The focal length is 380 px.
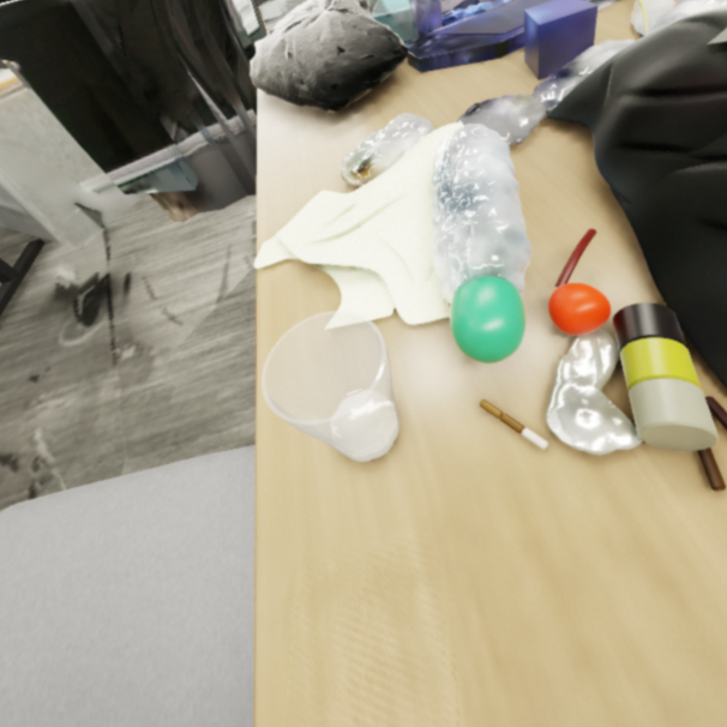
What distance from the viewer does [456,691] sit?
248 millimetres

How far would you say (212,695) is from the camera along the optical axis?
436mm

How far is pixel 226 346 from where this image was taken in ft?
4.868

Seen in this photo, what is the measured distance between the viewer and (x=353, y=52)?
0.625 m

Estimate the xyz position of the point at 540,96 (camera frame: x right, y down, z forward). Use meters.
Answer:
(0.267, -0.411, 0.494)

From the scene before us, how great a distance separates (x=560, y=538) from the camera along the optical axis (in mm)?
264

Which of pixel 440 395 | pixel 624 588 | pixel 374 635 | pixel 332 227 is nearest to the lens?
pixel 624 588

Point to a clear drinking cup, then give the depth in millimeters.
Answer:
(343, 396), 342 millimeters

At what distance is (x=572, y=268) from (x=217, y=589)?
49.5 centimetres

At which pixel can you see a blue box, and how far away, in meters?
(575, 26), 0.500 meters

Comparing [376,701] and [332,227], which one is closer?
[376,701]

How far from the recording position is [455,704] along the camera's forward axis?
24.6 cm

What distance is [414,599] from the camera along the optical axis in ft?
0.902

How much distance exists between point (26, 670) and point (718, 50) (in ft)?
3.232

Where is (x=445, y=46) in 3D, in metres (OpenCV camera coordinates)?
(0.172, -0.672, 0.676)

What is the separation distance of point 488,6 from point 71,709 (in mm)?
1328

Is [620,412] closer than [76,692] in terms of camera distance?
Yes

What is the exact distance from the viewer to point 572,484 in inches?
10.86

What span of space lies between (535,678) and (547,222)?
1.268 feet

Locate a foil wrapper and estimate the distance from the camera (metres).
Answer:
[580,401], 0.287 metres
